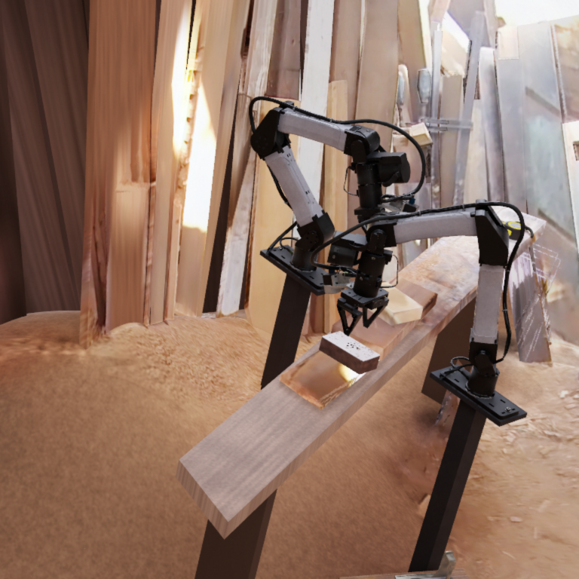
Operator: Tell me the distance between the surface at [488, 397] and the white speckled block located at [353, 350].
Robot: Around 33 centimeters.
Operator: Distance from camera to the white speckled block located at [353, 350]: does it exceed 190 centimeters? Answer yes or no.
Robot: yes
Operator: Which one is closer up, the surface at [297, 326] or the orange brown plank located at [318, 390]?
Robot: The orange brown plank located at [318, 390] sits closer.
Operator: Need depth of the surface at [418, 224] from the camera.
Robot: Close to 351 centimeters.
